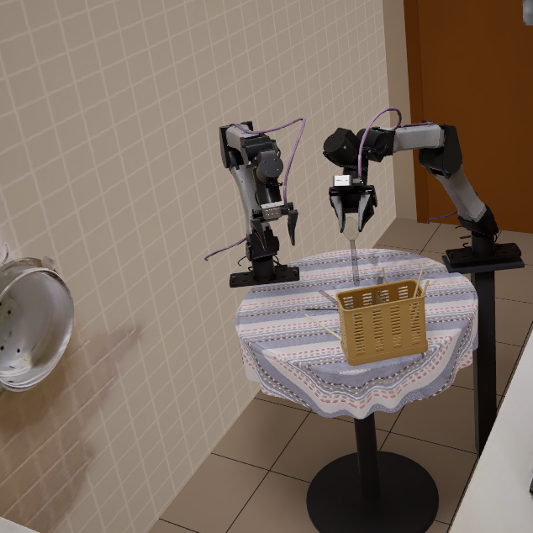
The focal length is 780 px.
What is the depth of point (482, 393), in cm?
236.3
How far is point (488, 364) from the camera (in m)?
2.324
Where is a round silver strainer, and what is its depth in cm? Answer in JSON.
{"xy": [27, 310], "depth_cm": 182.0}
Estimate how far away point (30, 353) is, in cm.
184.9
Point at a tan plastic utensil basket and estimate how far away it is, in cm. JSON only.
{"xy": [385, 344], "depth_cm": 181.5}
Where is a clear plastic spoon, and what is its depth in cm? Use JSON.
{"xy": [352, 229], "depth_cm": 169.9}
